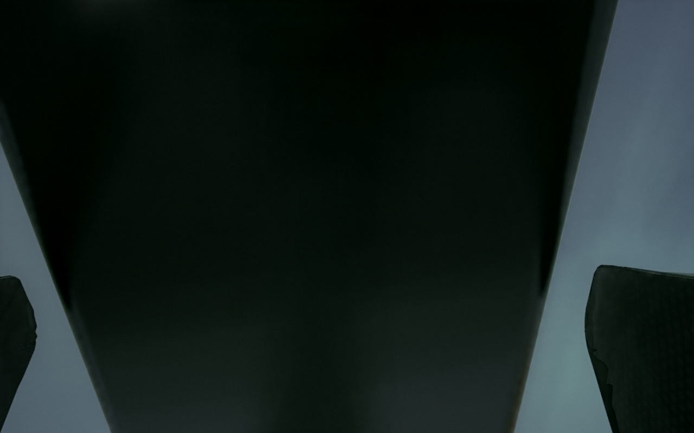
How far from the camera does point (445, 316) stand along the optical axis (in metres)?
0.110

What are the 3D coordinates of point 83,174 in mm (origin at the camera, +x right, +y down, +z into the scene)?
(-33, -5, 93)

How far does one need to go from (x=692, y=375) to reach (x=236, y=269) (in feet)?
0.193

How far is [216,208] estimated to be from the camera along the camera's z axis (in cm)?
9.7

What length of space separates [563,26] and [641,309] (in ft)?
0.116

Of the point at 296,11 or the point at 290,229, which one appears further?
the point at 290,229

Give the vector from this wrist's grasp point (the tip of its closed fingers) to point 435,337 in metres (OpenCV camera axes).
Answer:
(0.021, 0.012, 0.011)

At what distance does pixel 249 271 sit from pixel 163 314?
16 millimetres

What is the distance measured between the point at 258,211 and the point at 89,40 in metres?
0.030

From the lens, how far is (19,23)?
8.0cm

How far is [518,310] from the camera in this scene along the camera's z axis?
109 mm

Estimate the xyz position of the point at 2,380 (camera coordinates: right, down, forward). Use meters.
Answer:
(-0.047, 0.023, 0.102)

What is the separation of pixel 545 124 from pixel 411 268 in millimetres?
28

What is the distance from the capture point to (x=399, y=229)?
0.325 ft

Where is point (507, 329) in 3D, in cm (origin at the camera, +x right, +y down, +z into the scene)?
(2.4, 1.7, 11.2)

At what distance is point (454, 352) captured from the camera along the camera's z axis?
116 mm

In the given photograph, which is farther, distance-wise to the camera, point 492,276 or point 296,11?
point 492,276

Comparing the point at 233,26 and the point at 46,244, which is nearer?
the point at 233,26

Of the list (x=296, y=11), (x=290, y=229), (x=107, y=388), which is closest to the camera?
(x=296, y=11)

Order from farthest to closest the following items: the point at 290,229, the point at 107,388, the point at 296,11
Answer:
the point at 107,388, the point at 290,229, the point at 296,11

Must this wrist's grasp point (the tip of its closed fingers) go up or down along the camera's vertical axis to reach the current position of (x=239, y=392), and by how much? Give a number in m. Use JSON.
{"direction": "down", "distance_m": 0.022}

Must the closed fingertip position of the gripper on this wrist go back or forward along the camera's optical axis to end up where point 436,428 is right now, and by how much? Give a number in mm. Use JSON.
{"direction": "forward", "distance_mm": 27}

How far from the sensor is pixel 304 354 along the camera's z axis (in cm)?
11.6

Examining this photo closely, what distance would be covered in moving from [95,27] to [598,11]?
54 millimetres

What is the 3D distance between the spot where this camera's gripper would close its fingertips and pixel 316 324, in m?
0.013

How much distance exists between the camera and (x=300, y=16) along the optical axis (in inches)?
3.12

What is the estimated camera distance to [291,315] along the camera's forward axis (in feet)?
0.361
